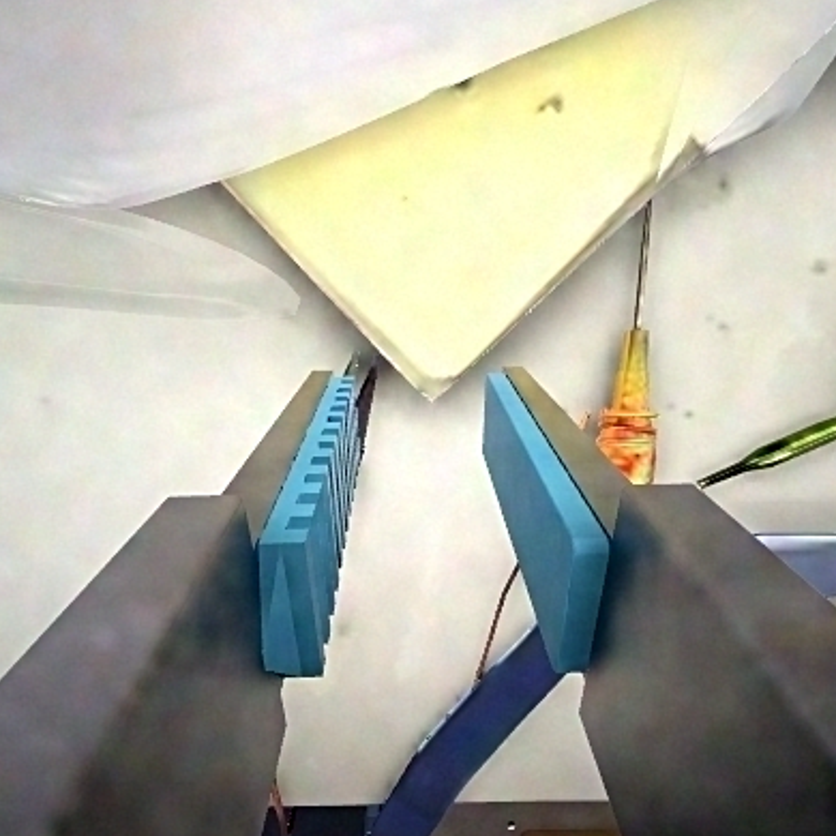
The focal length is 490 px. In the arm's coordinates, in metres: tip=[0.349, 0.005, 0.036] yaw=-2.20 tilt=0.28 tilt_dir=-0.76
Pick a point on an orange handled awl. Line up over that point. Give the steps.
Orange handled awl: pixel (620, 425)
Spot straight below the gripper: (404, 391)
Gap right in the picture ≈ 0.069 m
Gap up in the picture ≈ -0.012 m
Picture right, in the arm's axes = (cos(yaw), sin(yaw)) = (cos(-2.20), sin(-2.20)) = (-0.589, -0.808)
Picture up, in the arm's axes = (-sin(yaw), cos(yaw)) = (0.808, -0.589)
Move = gap right × picture right + gap up × picture up = 0.069 × (-0.589, -0.808) + (-0.012) × (0.808, -0.589) = (-0.050, -0.049) m
New position = tip + move = (0.349, 0.005) + (-0.050, -0.049) = (0.299, -0.044) m
Distance to move = √((-0.050)² + (-0.049)²) = 0.070 m
Lined up before moving (within 0.02 m)? 0.070 ≥ 0.02, so no
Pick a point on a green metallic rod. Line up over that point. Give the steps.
Green metallic rod: pixel (785, 451)
Spot straight below the gripper: (404, 391)
Gap right in the picture ≈ 0.132 m
Gap up in the picture ≈ -0.024 m
Picture right, in the arm's axes = (cos(yaw), sin(yaw)) = (cos(-2.20), sin(-2.20)) = (-0.589, -0.808)
Picture up, in the arm's axes = (-sin(yaw), cos(yaw)) = (0.808, -0.589)
Move = gap right × picture right + gap up × picture up = 0.132 × (-0.589, -0.808) + (-0.024) × (0.808, -0.589) = (-0.097, -0.093) m
New position = tip + move = (0.349, 0.005) + (-0.097, -0.093) = (0.252, -0.088) m
Distance to move = √((-0.097)² + (-0.093)²) = 0.134 m
Lined up before moving (within 0.02 m)? 0.134 ≥ 0.02, so no
